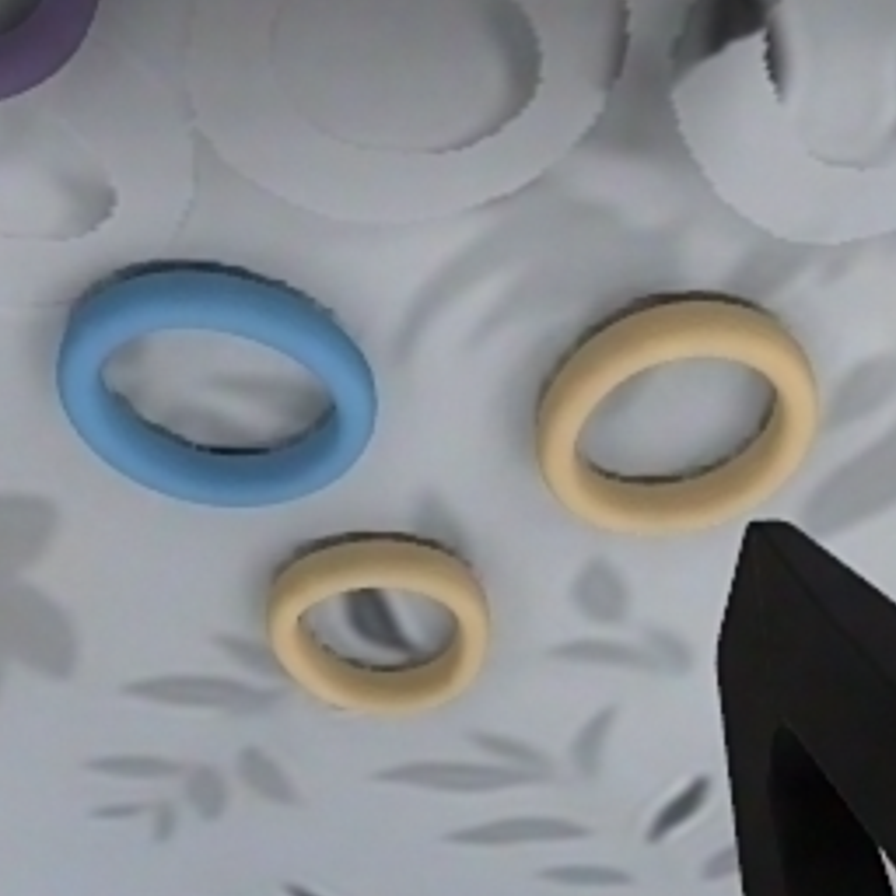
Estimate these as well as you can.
Could you tell me the width of the blue ring located at (232, 484), in millimeters? Leave out the unit.
Answer: 41
What would you say the width of the light orange hair tie located at (659, 344) is, in millimeters? Leave out the unit.
Answer: 37
